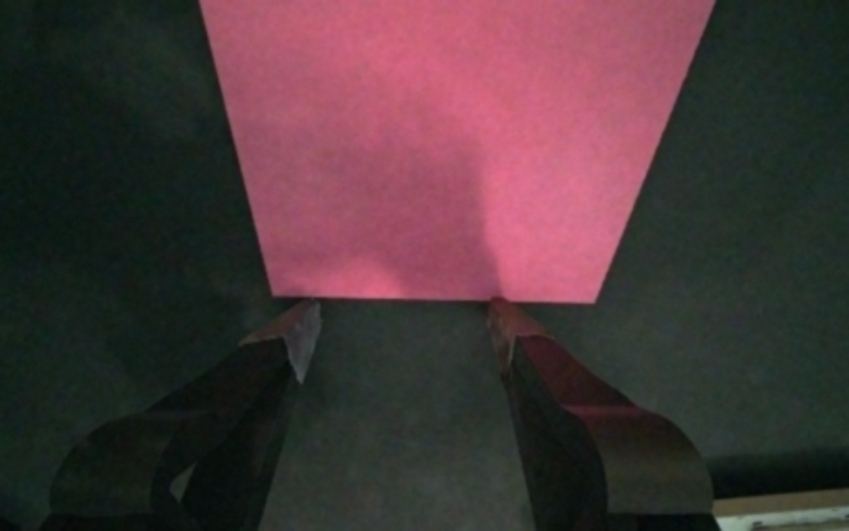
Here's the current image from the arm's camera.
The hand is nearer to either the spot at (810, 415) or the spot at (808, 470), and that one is the spot at (810, 415).
